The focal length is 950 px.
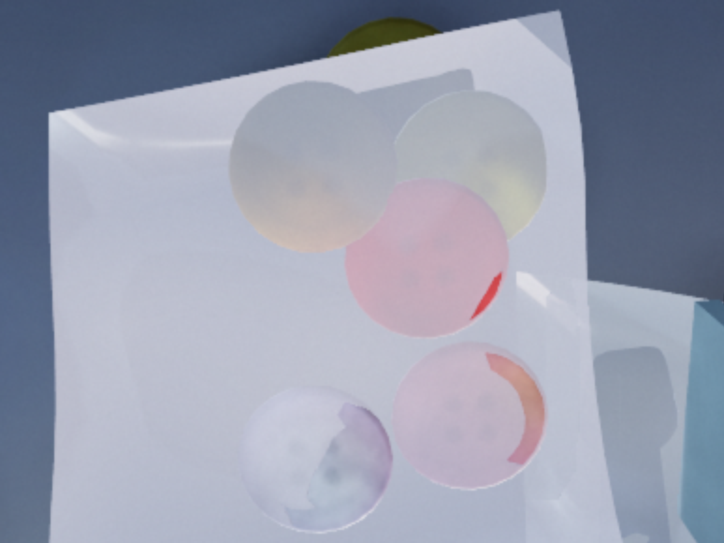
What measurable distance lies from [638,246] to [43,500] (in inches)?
2.86

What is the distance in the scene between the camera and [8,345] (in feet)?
0.33

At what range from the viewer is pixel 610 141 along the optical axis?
0.10 meters

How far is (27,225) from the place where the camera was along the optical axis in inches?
3.76

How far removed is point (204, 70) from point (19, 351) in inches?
1.44

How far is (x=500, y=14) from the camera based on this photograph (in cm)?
9.1

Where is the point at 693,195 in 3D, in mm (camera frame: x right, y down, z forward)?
(34, -8, 100)

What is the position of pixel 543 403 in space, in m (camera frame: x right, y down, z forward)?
(0.017, 0.013, 0.092)

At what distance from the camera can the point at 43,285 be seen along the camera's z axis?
3.86 inches

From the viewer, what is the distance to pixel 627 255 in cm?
10.2

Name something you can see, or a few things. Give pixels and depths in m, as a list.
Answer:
- button packet (279, 470): 0.091 m

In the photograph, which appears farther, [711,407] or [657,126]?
[657,126]

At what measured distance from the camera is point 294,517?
0.09 meters

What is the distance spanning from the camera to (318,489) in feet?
0.30

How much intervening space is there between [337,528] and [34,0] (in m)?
0.06
